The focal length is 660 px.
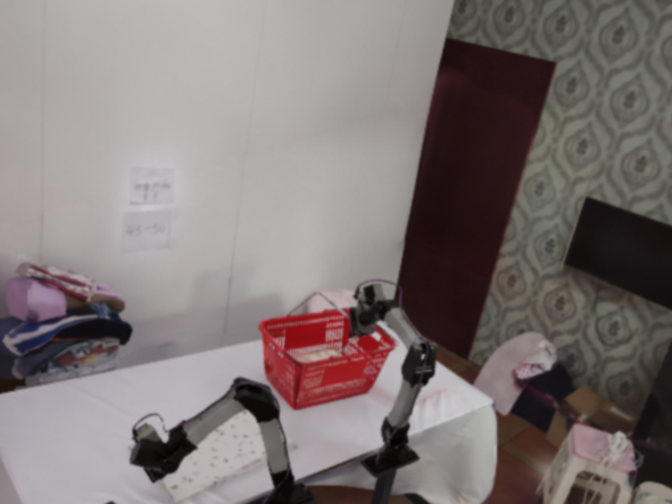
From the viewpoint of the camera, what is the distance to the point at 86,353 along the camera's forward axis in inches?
100.39

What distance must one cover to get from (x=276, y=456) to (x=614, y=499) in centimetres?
220.1

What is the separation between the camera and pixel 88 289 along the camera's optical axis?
2.592m

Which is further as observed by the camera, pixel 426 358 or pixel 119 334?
pixel 119 334

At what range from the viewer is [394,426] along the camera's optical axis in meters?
2.234

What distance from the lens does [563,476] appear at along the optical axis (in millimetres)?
3065

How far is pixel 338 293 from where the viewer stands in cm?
397.9

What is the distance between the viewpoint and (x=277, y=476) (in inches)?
76.20

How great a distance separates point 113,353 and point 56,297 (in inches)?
13.57

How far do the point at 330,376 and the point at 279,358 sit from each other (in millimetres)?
205

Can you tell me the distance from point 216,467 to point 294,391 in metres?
0.442

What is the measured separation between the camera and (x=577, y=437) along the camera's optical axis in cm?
314.1

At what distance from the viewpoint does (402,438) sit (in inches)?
90.42

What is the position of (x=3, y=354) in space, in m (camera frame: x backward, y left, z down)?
(-2.452, 1.227, 0.379)

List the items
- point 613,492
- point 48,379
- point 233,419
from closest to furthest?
point 233,419
point 48,379
point 613,492

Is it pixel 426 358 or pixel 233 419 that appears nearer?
pixel 426 358

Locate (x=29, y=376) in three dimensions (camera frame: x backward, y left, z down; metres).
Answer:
(-2.477, 1.141, 0.462)
